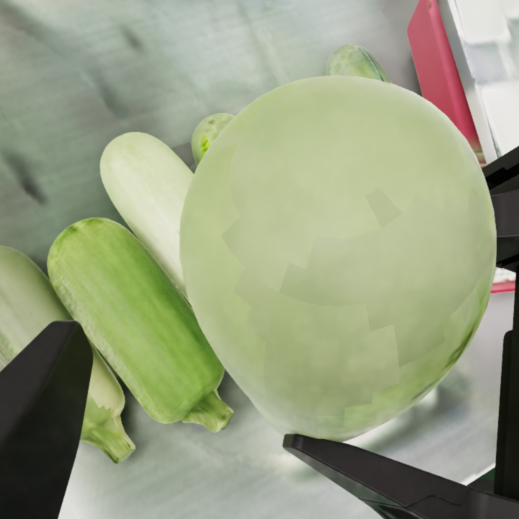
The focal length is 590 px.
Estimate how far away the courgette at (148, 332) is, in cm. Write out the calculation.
Actual span ~ 19.0 cm
Opposite edges: (66, 227), (224, 429)
Apparent span = sqrt((224 - 66)**2 + (429 - 227)**2) = 256 px
Distance from the camera = focal length * actual span / apparent span = 590 * 19.0 / 256 = 43.8 cm
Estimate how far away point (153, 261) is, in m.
0.454
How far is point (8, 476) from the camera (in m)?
0.077
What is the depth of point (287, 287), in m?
0.084
